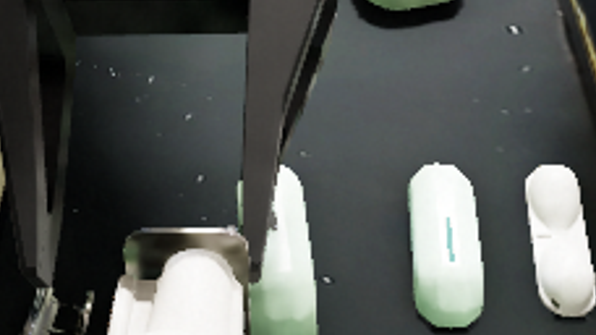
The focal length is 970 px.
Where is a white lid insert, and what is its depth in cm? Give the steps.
Pixel: (563, 249)
Edges: (549, 165), (571, 316)
Size in pixels = sqrt((571 - 549)**2 + (316 - 165)**2) = 153 px
Real size ~ 5.0 cm
Distance from the camera = focal length * real size / size in pixels = 970 * 5.0 / 153 = 31.7 cm
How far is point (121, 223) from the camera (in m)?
0.32
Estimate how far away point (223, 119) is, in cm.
35.6
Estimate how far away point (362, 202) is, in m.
0.33
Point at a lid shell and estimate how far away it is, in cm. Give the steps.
Pixel: (443, 197)
Edges: (441, 165), (451, 326)
Size in pixels = sqrt((451 - 441)**2 + (326 - 165)**2) = 161 px
Real size ~ 5.3 cm
Distance from the camera = focal length * real size / size in pixels = 970 * 5.3 / 161 = 31.9 cm
